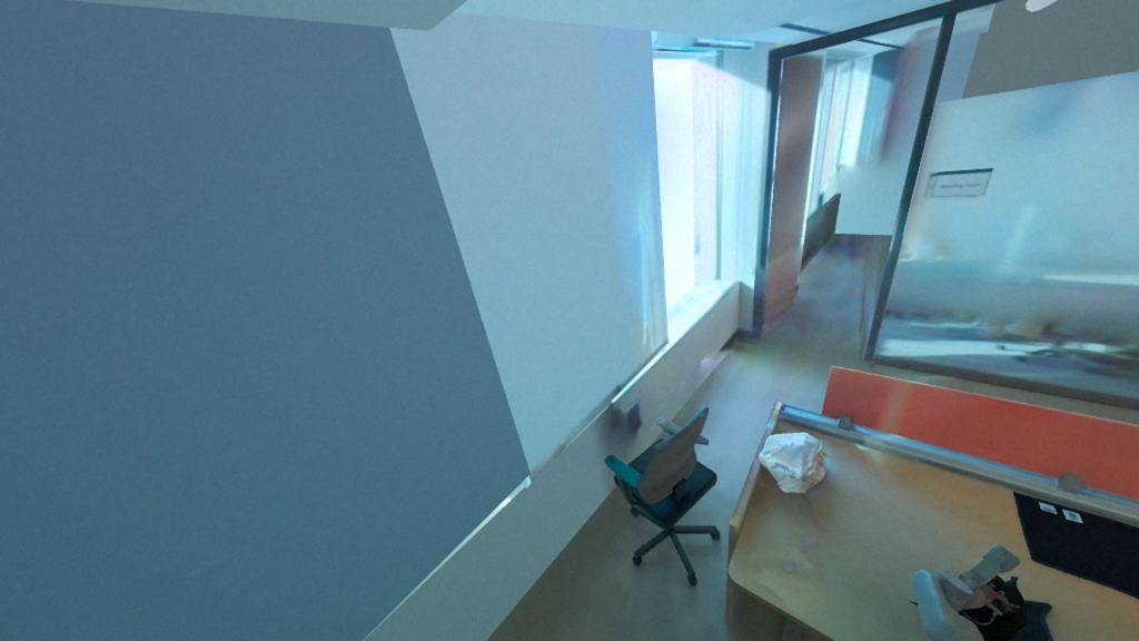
What's the actual width of the white bag at [791, 463] in meters?
0.30 m
Estimate the camera's range to the office chair at [672, 475]. [meters]
1.74 m
Estimate depth: the white bag at [791, 463]. [meters]
1.56 m
